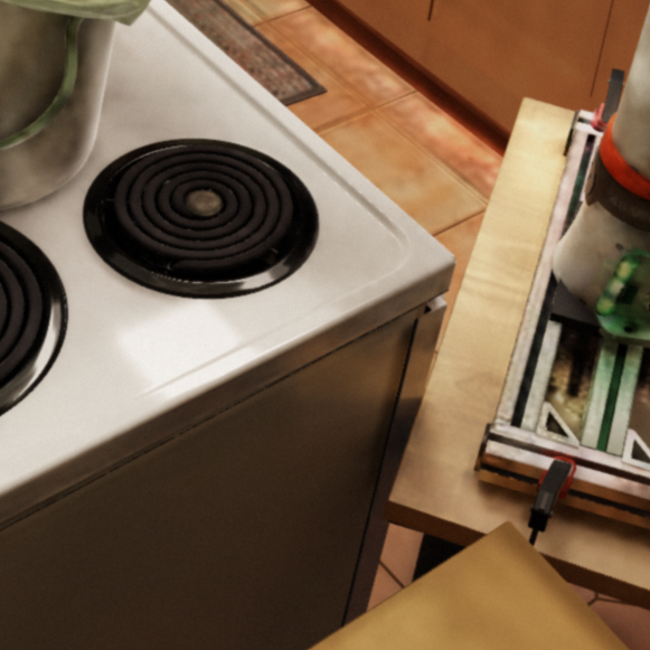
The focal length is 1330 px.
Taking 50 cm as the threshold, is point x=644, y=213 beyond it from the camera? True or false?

True.

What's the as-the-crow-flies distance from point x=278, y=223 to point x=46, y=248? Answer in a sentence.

It's about 19.2 cm.

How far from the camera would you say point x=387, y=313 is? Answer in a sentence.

Point x=387, y=313 sits about 105.4 cm away.

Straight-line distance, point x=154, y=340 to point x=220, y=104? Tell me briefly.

29.4 cm or so.

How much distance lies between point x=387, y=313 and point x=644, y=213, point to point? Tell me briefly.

Roughly 26.1 cm.

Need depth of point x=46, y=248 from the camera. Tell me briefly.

Roughly 103.5 cm from the viewpoint.

